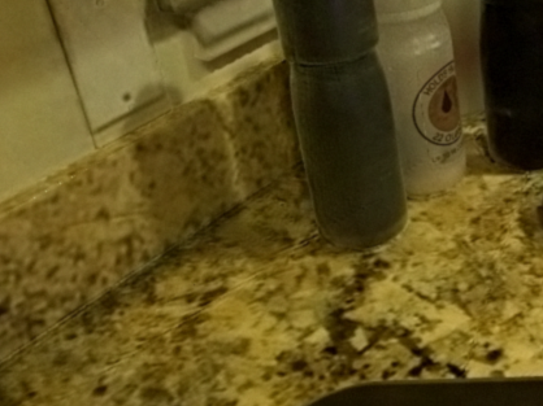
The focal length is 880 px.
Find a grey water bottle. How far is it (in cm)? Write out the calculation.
Position in the image: (344, 215)
Endpoints: (293, 114), (390, 97)
Apparent span = sqrt((390 - 293)**2 + (114 - 97)**2) = 98 px
True span ~ 7.1 cm
Depth = focal length * true span / apparent span = 880 * 7.1 / 98 = 63.8 cm
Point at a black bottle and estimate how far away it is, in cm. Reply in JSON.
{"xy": [522, 122], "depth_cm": 71.2}
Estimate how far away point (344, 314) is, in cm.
60.3
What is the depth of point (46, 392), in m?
0.574
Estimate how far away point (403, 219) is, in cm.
67.5
